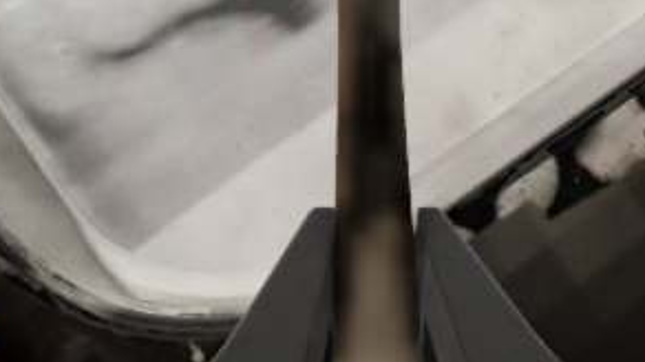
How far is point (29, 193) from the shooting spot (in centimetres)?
27.5

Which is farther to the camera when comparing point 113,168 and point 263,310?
point 113,168

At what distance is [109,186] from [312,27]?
128mm

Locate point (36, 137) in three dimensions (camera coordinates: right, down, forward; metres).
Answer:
(-0.138, -0.021, 0.313)

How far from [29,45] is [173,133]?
8.1cm

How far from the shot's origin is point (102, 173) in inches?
12.41

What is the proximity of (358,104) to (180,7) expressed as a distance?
0.901 feet

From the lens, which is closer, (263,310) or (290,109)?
(263,310)

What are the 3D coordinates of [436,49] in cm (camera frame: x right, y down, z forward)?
(6.0, -7.0, 32.7)

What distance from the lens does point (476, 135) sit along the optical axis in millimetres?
319

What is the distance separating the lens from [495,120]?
32.2cm

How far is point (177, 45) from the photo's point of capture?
1.043 feet

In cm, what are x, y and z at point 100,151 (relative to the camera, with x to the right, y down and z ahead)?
(-10.8, -1.5, 31.5)

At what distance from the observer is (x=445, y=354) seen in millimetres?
63

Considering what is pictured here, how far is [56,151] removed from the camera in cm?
31.4

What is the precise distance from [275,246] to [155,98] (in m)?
0.095

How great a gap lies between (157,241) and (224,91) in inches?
3.17

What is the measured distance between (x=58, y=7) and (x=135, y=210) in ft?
0.352

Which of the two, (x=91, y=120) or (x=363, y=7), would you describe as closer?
(x=363, y=7)

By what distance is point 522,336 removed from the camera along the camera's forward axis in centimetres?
5.6

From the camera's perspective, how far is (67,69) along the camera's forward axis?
0.314 metres
